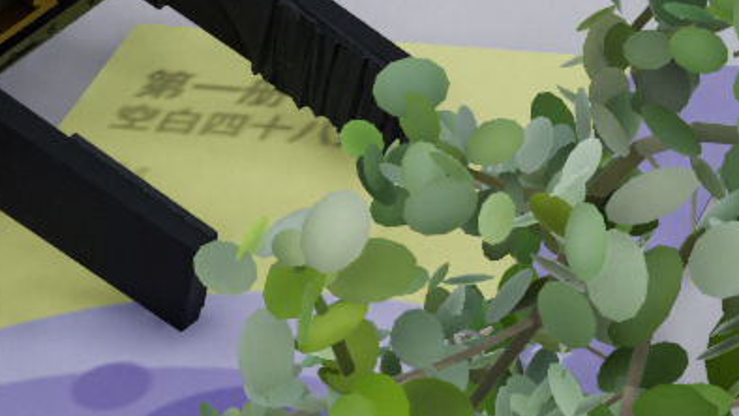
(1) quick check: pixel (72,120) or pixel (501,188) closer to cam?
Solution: Pixel (501,188).
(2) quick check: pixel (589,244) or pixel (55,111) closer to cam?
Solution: Pixel (589,244).
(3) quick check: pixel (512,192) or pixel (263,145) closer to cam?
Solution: Pixel (512,192).
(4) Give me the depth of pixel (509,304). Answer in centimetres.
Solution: 94 centimetres.
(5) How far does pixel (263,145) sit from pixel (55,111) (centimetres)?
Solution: 7 centimetres.
